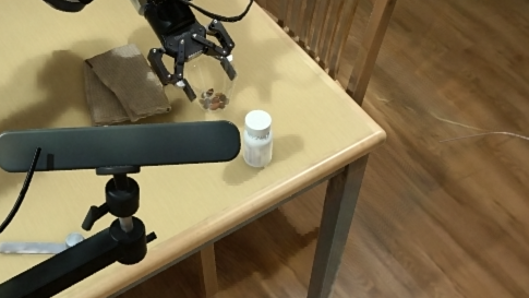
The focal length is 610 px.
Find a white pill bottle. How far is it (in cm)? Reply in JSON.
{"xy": [252, 147], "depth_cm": 103.6}
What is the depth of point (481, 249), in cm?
191.1
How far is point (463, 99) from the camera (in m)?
2.26
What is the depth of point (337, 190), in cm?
128.4
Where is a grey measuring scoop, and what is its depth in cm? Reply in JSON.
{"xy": [20, 249], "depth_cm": 97.1}
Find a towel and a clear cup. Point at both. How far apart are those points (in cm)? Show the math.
Towel: pixel (110, 84), depth ~ 113.8 cm
Clear cup: pixel (215, 69), depth ~ 106.5 cm
Gap across the image ~ 20.3 cm
Depth gap = 113.8 - 106.5 = 7.3 cm
Distance = sqrt(gap across the image**2 + depth gap**2) = sqrt(20.3**2 + 7.3**2) = 21.6 cm
